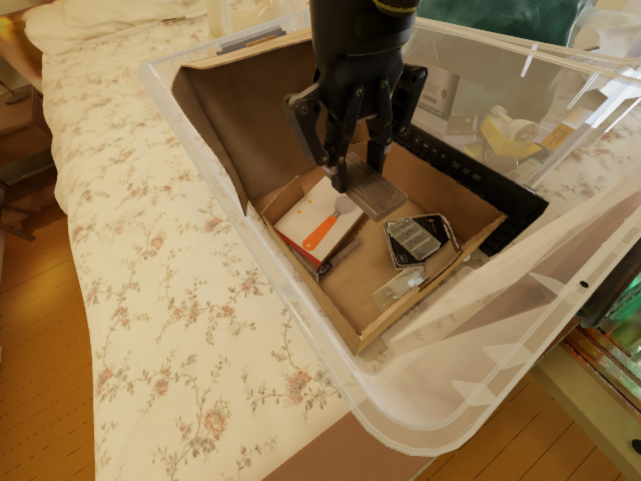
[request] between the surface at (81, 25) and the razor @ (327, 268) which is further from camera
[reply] surface at (81, 25)
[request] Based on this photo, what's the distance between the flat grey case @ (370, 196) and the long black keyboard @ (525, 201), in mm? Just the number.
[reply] 253
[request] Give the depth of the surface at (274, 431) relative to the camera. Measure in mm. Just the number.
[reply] 318
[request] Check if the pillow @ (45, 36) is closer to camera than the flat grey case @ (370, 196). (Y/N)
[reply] N
